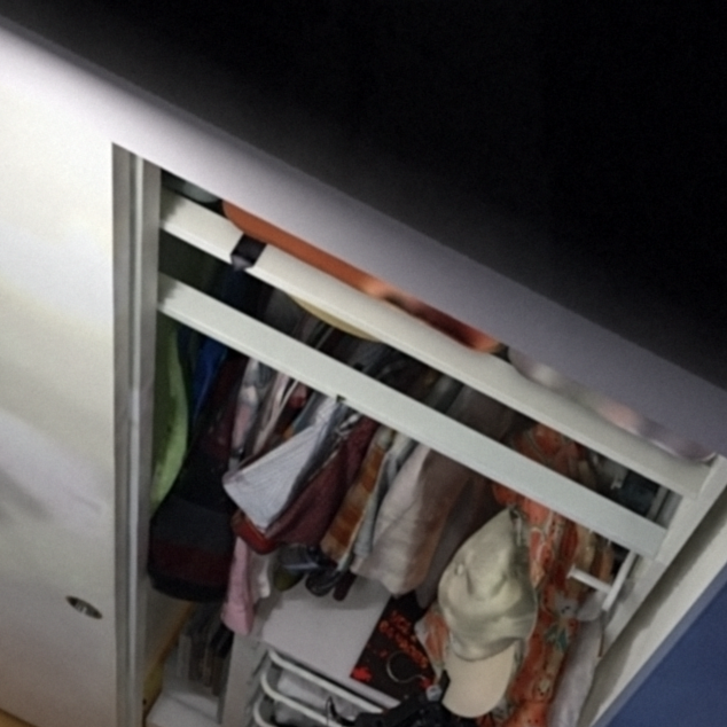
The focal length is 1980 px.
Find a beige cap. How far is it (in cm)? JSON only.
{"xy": [489, 636], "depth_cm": 233.6}
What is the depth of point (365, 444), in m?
2.589
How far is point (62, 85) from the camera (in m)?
1.634
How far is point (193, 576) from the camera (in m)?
3.040
